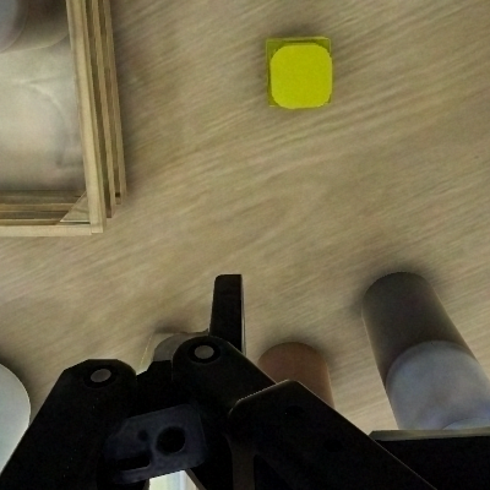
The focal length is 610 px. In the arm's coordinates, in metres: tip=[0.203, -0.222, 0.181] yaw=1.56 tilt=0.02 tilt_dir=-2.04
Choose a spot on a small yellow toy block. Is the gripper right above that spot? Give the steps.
Small yellow toy block: pixel (297, 87)
Going straight down, the gripper lands at: (314, 147)
Error right in the image: about -0.012 m
Error up in the image: about 0.041 m
Image right, in the arm's axes = (cos(yaw), sin(yaw)) = (cos(1.56), sin(1.56)) = (0.011, 1.000)
Image up, in the arm's axes = (-sin(yaw), cos(yaw)) = (-1.000, 0.011)
Move = error right * image right + error up * image up = -0.012 * (0.011, 1.000) + 0.041 * (-1.000, 0.011) = (-0.041, -0.012) m
Target = tip + move = (0.203, -0.222) + (-0.041, -0.012) = (0.162, -0.234) m
Length of the move = sqrt((-0.041)^2 + (-0.012)^2) = 0.043 m
Lined up (within 0.02 m)? 0.043 >= 0.02, so no
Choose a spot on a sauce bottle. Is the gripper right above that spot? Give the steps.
Sauce bottle: pixel (447, 382)
Going straight down, the gripper lands at: (314, 147)
Error right in the image: about 0.047 m
Error up in the image: about -0.078 m
Image right, in the arm's axes = (cos(yaw), sin(yaw)) = (cos(1.56), sin(1.56)) = (0.011, 1.000)
Image up, in the arm's axes = (-sin(yaw), cos(yaw)) = (-1.000, 0.011)
Move = error right * image right + error up * image up = 0.047 * (0.011, 1.000) + (-0.078) * (-1.000, 0.011) = (0.079, 0.046) m
Target = tip + move = (0.203, -0.222) + (0.079, 0.046) = (0.282, -0.176) m
Length of the move = sqrt(0.079^2 + 0.046^2) = 0.091 m
Lined up (within 0.02 m)? 0.091 >= 0.02, so no
